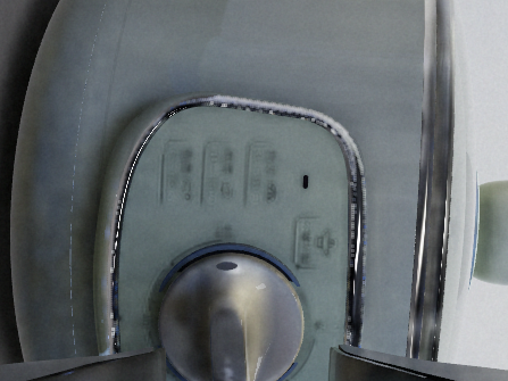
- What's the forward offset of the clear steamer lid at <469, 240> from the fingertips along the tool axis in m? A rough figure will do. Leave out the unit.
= 0.06
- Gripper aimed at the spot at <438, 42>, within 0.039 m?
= no
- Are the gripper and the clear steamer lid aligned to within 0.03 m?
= no
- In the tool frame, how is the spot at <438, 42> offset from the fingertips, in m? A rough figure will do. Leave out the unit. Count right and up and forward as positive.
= 0.05, 0.07, 0.05
